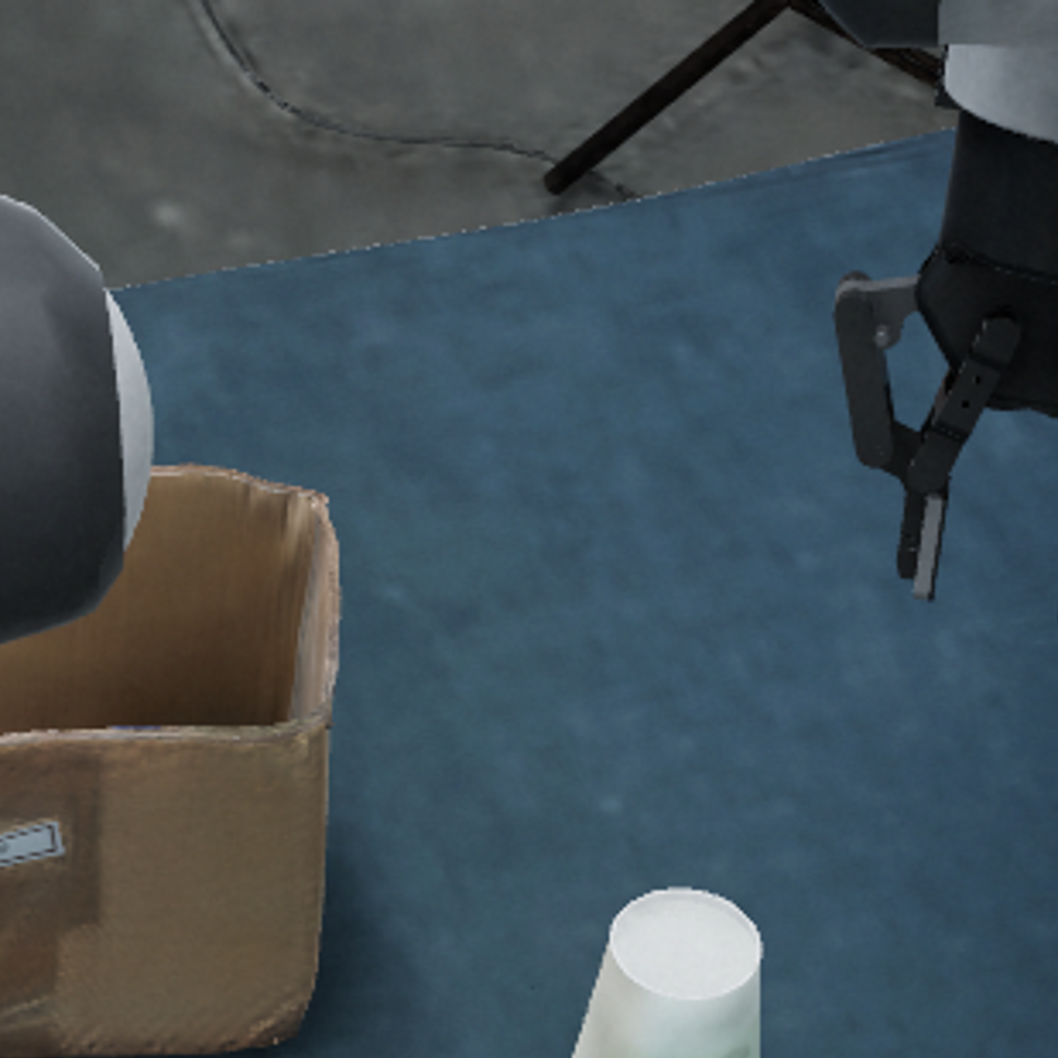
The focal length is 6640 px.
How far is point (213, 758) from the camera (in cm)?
221.0
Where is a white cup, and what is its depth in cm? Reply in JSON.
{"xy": [662, 1032], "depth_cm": 223.9}
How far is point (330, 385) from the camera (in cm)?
257.2
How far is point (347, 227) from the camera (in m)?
3.80
